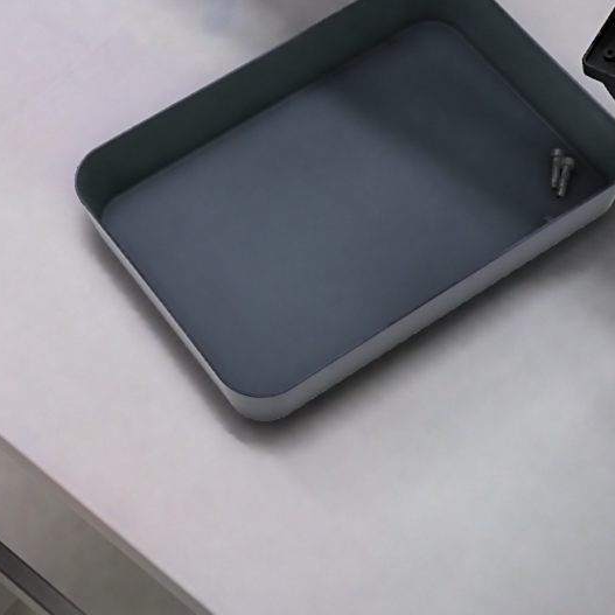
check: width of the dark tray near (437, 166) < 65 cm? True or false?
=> true
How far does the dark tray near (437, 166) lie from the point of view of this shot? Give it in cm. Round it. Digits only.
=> 96
